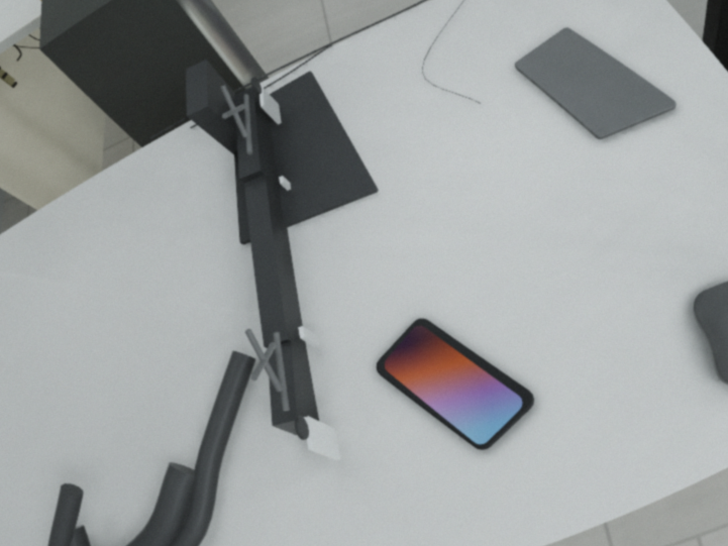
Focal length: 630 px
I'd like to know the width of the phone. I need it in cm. 7 centimetres
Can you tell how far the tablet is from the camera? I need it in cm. 69 centimetres
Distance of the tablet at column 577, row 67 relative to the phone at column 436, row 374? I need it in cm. 38 centimetres
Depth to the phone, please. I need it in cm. 60 centimetres
